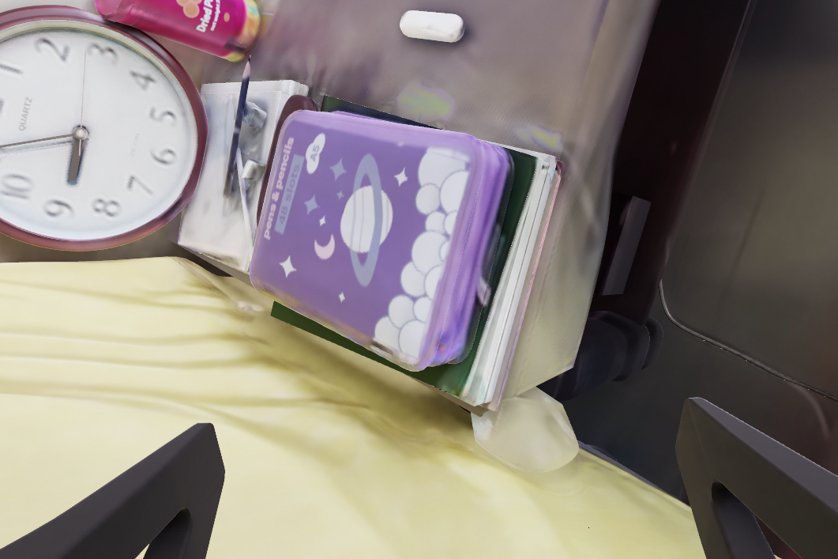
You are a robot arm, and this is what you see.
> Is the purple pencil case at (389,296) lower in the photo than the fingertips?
no
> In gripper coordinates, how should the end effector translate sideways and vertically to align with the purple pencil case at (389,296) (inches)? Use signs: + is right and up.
(-1.7, -6.0)
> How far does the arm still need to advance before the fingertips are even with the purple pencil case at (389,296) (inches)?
11.7
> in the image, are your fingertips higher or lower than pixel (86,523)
higher
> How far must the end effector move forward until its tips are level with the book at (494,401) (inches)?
11.4
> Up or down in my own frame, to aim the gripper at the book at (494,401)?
down
